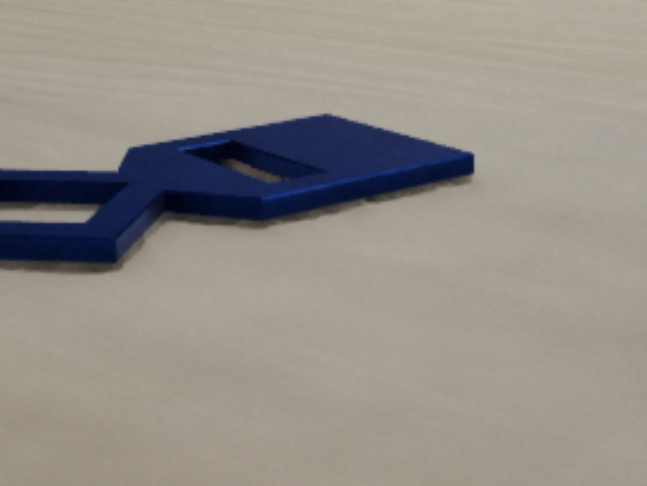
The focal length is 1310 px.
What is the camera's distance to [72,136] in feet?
0.68

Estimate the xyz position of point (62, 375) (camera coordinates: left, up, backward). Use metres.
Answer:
(0.023, -0.012, -0.117)

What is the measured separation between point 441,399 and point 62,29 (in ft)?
0.75

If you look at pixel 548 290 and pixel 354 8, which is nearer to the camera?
pixel 548 290

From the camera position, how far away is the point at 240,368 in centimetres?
11.8

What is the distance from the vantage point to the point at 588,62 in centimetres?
26.1

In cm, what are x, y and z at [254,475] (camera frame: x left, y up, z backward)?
(0.5, -1.7, -9.9)

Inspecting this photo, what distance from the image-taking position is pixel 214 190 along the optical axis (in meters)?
0.16

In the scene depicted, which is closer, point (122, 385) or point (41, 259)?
point (122, 385)

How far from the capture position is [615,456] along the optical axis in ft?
0.33

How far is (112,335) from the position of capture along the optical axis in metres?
0.13

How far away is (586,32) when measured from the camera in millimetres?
300

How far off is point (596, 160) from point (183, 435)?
99 millimetres

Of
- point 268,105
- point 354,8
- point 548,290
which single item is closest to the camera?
point 548,290

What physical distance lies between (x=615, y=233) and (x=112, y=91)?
118 millimetres

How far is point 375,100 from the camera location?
229 mm
